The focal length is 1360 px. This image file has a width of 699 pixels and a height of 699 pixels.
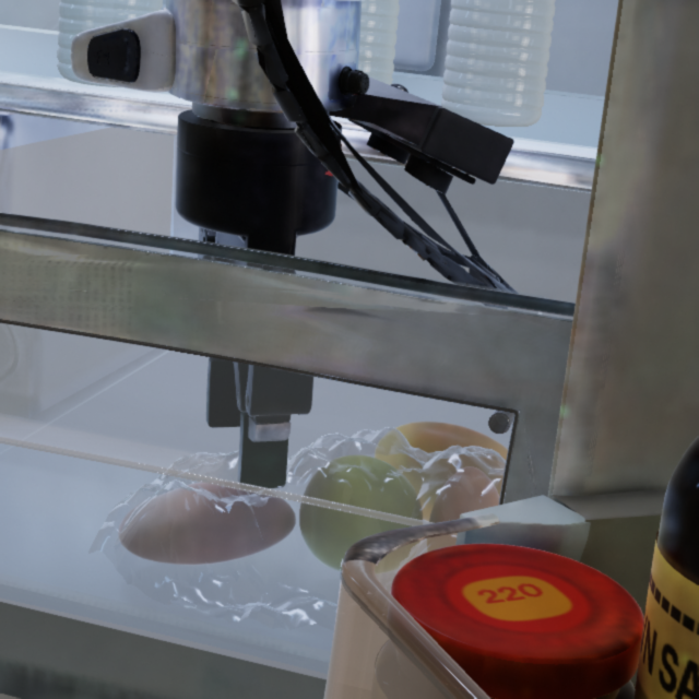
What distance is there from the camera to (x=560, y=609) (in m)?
0.355

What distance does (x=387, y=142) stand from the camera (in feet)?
2.179

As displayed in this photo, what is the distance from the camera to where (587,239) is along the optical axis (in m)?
0.401

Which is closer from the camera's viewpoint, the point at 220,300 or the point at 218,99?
the point at 220,300

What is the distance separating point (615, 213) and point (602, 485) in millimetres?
87

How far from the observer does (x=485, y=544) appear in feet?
1.272

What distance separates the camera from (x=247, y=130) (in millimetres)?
586

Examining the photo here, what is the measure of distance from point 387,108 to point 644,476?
0.782 feet

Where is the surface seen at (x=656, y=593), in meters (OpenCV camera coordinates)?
(0.074, 0.058, 0.325)

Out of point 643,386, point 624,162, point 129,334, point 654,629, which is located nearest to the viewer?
point 654,629

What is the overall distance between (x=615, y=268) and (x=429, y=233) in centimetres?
11.6

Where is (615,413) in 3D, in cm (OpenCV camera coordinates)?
(8.2, 2.0, 41.9)

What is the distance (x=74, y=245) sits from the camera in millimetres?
536

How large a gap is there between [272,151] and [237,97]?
28 mm

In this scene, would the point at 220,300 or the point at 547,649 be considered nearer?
the point at 547,649

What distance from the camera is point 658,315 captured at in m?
0.415

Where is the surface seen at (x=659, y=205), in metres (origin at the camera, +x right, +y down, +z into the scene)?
(0.092, -0.043, 0.403)

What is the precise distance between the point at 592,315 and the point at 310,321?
0.446ft

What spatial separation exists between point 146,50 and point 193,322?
0.145 meters

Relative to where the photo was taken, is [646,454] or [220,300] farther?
[220,300]

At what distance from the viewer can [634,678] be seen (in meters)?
0.432

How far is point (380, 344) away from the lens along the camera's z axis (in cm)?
50.4

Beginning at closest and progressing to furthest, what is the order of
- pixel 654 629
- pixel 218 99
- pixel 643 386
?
pixel 654 629
pixel 643 386
pixel 218 99
